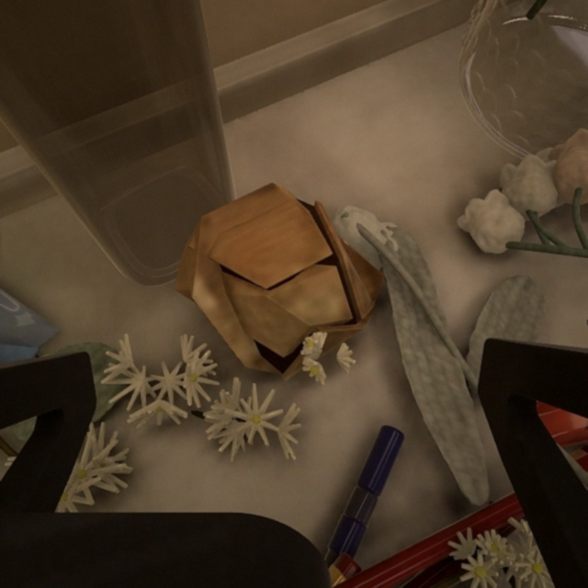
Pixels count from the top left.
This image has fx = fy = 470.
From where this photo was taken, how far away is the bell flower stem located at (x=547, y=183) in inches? It's 7.5 inches away.
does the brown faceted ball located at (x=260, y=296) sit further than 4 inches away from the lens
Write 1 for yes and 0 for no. 1
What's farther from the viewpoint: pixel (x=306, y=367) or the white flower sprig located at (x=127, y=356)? Looks like the white flower sprig located at (x=127, y=356).
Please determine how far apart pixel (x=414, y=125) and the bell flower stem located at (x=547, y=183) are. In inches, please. About 2.8 inches, straight-line.
